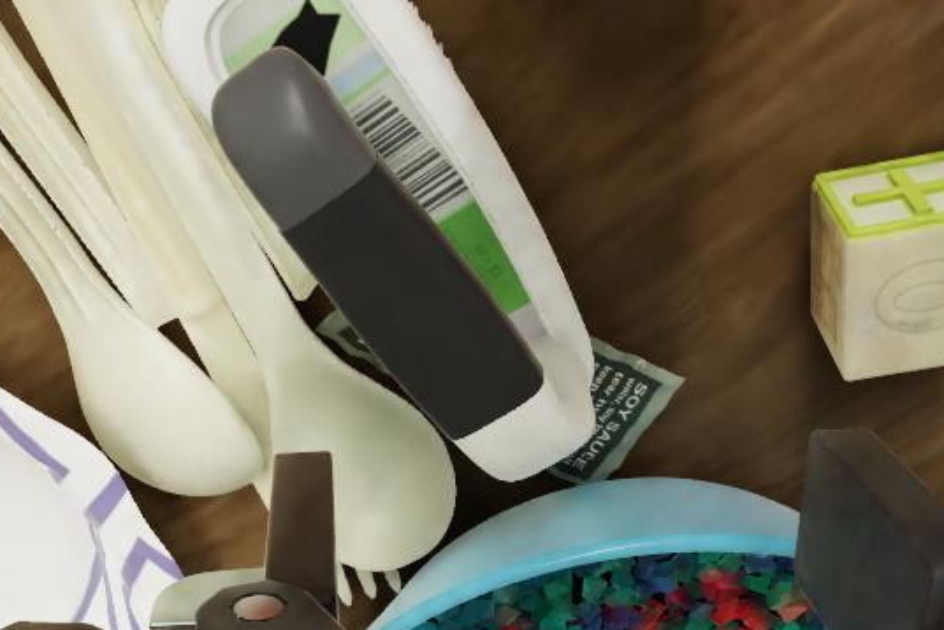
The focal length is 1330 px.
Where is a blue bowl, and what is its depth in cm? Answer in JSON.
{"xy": [760, 523], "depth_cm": 24.1}
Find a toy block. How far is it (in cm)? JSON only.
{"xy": [904, 231], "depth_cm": 23.4}
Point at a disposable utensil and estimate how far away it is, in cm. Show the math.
Pixel: (53, 162)
Endpoints: (30, 170), (79, 135)
Span in the image = √((79 − 30)² + (170 − 135)²) = 60 px
Physical span ≈ 1.2 cm
Distance = focal length × physical span ÷ span in the image = 1330 × 1.2 ÷ 60 = 26.6 cm
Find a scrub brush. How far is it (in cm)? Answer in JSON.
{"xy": [377, 189], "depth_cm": 19.5}
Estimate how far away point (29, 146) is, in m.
0.260
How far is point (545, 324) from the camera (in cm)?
24.8
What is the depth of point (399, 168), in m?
0.233
